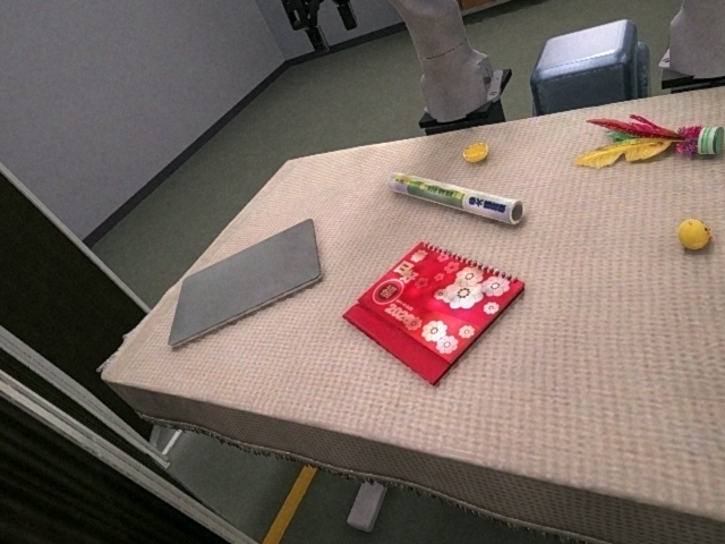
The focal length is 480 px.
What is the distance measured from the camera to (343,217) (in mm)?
971

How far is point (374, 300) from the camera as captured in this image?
0.716 m

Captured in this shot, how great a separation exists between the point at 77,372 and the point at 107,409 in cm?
15.2

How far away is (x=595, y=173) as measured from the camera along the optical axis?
73.7cm

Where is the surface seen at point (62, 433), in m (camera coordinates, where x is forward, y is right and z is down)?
(0.896, -0.545, 0.295)

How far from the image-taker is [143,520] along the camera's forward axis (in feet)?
3.179

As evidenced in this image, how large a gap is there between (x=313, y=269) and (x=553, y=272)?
0.409m

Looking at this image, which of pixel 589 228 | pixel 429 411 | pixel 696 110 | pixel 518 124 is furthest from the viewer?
pixel 518 124

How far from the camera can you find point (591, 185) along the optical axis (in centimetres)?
72.1

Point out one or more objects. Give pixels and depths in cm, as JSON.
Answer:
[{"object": "grey laptop", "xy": [278, 260], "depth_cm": 92.2}, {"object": "yellow duck", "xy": [691, 229], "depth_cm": 53.5}, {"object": "red rectangular stationery", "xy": [429, 320], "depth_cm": 63.8}, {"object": "colourful feather shuttlecock", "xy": [638, 143], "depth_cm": 72.0}]

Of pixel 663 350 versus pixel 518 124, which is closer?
pixel 663 350

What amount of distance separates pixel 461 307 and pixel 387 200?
37.9 centimetres

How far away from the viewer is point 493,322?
60.1 centimetres

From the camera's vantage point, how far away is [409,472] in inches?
22.76

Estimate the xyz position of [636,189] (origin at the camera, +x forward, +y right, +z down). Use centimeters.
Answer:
(67.2, 39.8, -11.9)

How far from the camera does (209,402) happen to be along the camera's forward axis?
0.731 meters

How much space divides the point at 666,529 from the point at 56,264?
1.790 meters

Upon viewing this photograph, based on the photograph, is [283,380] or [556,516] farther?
[283,380]
